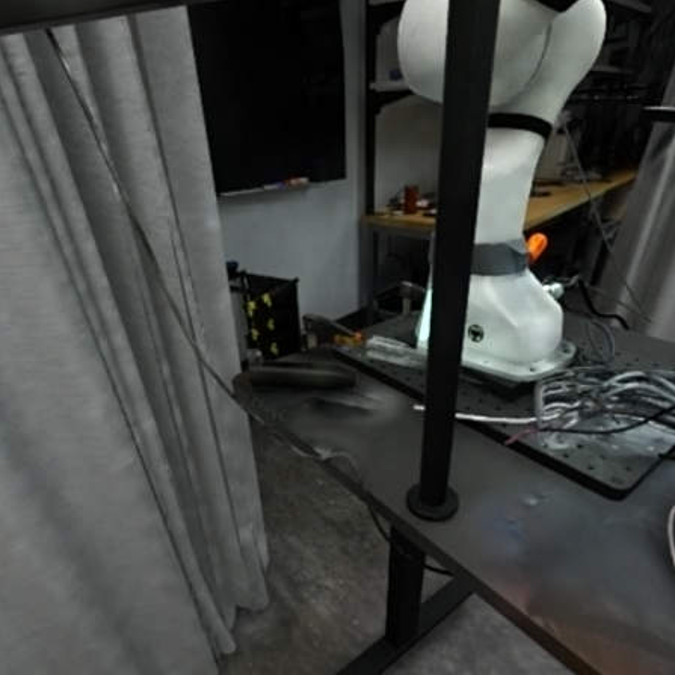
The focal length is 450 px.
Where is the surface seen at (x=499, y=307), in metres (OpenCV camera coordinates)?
(0.199, -0.029, 0.567)

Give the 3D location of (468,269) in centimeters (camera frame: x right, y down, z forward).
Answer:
(9.0, -4.1, 32.1)

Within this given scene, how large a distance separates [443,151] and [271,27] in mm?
2306

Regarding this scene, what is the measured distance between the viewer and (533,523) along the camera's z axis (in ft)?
1.258

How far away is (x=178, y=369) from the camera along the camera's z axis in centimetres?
90.5

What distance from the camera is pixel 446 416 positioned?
359 millimetres

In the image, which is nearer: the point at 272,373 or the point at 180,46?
the point at 272,373

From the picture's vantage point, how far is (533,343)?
560mm

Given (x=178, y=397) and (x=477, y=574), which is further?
(x=178, y=397)

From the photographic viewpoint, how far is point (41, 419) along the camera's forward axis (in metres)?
0.707

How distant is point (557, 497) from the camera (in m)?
0.413

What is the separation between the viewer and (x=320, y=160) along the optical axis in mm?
2653

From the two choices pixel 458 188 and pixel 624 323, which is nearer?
pixel 458 188

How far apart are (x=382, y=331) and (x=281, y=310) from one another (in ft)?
5.270

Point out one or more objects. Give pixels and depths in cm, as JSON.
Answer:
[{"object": "dark olive-green cylinder", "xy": [263, 378], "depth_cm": 61.6}]

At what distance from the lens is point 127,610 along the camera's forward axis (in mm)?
866

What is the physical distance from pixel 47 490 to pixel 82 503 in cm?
7.3

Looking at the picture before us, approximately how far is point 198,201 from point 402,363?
0.521 meters
